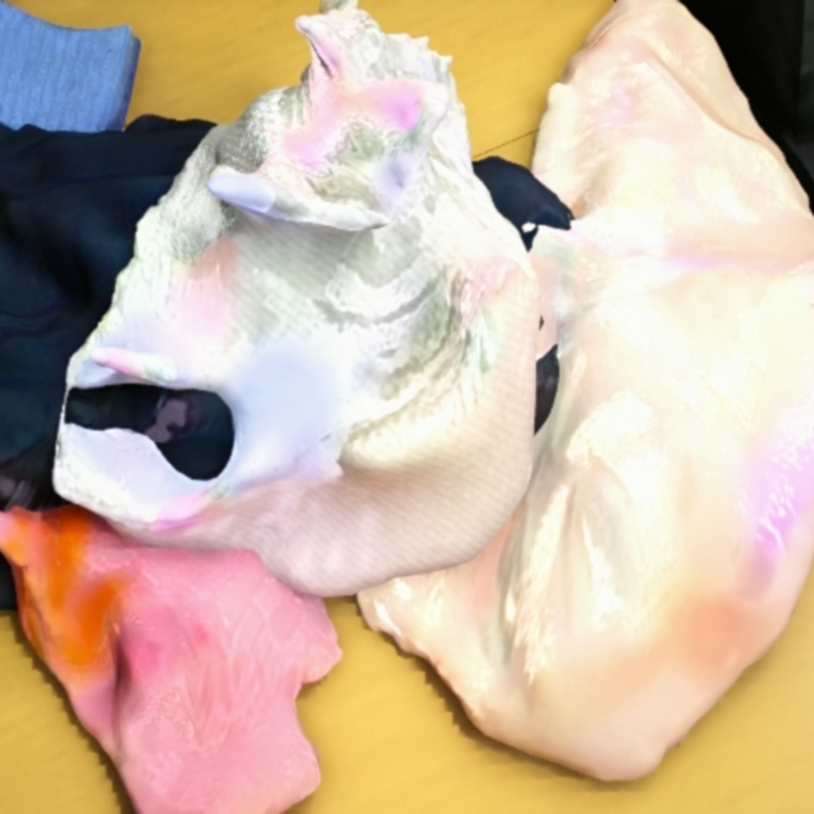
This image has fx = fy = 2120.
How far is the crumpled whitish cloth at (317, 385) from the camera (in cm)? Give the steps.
Real size ≈ 22.1 cm
Edges: (238, 549), (457, 99)
Size in pixels = √((457 - 238)² + (549 - 99)²) = 500 px
Distance = focal length · real size / size in pixels = 2120 · 22.1 / 500 = 93.7 cm
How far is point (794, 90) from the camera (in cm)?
166.2
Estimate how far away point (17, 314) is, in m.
0.980
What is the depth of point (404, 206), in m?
0.890
